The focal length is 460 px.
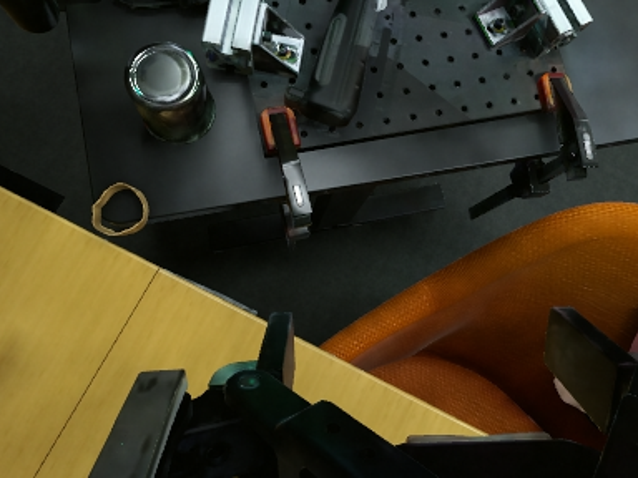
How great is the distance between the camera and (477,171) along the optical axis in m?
1.229

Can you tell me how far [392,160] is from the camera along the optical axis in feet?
1.381

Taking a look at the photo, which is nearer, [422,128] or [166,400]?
[166,400]

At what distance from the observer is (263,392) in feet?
0.344

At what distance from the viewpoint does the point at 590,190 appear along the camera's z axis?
4.093 ft

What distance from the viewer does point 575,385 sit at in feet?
0.443

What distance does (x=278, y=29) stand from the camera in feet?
1.328

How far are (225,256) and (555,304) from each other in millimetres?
810

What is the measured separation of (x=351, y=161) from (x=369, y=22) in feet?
0.396

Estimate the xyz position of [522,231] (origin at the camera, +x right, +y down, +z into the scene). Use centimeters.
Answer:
(19.7, -0.7, 43.6)

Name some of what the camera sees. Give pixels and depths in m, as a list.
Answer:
- metal cup (178,113): 0.356 m
- brown ring (110,190): 0.385 m

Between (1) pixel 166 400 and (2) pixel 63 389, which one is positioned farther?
(2) pixel 63 389

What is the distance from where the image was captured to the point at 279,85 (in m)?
0.410

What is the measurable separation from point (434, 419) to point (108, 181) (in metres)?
0.339

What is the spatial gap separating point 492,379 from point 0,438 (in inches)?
24.44

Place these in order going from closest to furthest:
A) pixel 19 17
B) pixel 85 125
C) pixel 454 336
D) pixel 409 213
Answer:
pixel 19 17, pixel 85 125, pixel 454 336, pixel 409 213

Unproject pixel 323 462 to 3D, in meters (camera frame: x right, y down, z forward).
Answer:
(0.001, 0.039, 0.080)

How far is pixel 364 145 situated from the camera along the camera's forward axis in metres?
0.421
